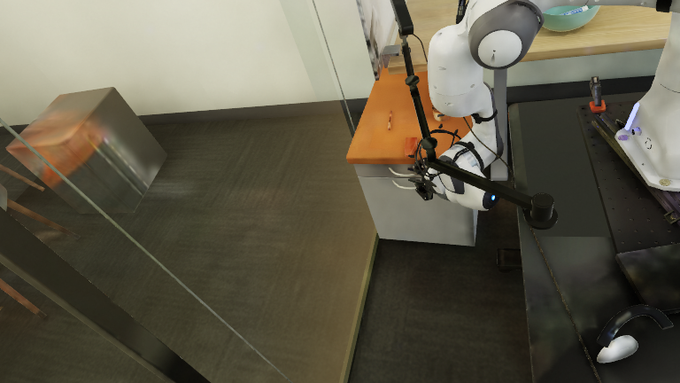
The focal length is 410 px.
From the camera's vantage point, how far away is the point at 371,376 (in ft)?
4.573

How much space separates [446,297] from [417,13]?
3.374 feet

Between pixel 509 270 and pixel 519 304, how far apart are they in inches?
4.87

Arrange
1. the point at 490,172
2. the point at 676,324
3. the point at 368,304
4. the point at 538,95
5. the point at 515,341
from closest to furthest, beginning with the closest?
the point at 676,324 → the point at 515,341 → the point at 368,304 → the point at 490,172 → the point at 538,95

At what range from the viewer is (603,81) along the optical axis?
1.889m

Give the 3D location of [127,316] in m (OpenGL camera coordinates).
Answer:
(-0.291, -0.171, -0.554)

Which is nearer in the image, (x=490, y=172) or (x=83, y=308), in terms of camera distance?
(x=83, y=308)

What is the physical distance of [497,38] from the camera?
25.65 inches

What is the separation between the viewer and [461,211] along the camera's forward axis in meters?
1.441

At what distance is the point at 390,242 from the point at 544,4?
1.202m

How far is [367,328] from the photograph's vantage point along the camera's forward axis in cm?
151.0

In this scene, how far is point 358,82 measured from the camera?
7.335 ft

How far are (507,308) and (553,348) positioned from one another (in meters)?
0.802

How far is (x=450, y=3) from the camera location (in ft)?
4.651

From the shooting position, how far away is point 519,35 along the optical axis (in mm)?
645

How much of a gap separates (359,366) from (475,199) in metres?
0.777

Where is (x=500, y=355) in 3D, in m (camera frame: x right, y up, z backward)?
(0.525, -0.536, -1.325)

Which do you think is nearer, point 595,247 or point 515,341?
point 595,247

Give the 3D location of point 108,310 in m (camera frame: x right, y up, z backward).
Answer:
(-0.301, -0.155, -0.527)

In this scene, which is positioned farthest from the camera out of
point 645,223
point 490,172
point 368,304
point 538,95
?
point 538,95

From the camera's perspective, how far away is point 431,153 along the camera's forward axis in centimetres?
93.5

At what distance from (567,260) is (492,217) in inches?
37.05

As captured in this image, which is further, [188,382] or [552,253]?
[552,253]
